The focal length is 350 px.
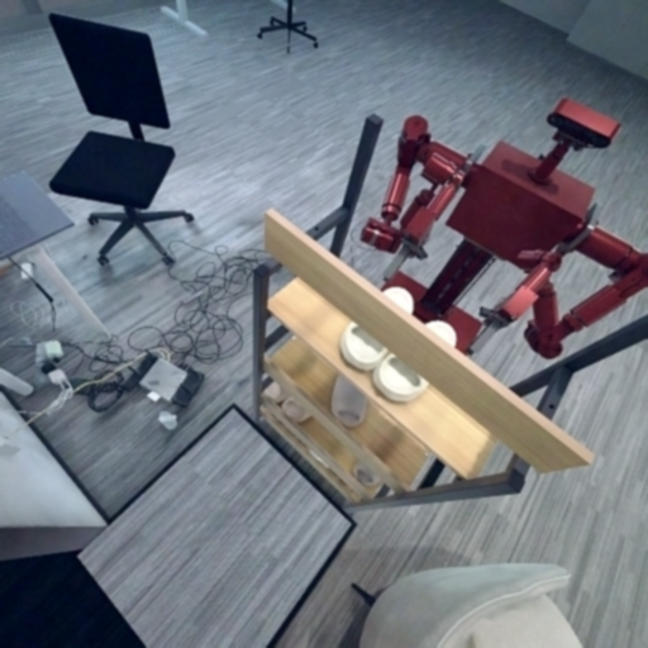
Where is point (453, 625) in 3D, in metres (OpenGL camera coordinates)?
(0.316, -0.736, -0.850)

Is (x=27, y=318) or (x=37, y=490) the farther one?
(x=27, y=318)

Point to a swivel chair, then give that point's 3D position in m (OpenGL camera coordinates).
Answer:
(124,62), at (-0.902, 1.182, -1.578)

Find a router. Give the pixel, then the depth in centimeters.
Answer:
[175,390], 169.6 centimeters

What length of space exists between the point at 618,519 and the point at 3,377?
9.602 ft

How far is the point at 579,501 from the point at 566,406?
50.8 cm

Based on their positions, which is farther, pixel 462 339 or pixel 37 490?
pixel 462 339

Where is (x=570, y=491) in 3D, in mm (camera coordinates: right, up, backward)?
(1261, -859, -1786)

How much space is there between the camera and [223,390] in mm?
1774

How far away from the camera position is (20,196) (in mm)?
1235

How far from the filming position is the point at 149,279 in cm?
203.0

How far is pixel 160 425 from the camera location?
164.5cm

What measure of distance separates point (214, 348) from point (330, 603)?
1.262 m

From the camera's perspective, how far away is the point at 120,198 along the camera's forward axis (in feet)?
5.445

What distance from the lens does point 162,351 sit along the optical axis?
1.827 meters

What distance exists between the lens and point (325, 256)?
0.548m

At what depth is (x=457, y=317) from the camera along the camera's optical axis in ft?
6.248

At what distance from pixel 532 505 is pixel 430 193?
165.1 cm

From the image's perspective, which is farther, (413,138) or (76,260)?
(76,260)

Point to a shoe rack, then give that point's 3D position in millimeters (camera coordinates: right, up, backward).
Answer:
(401, 444), at (243, -377, -1087)
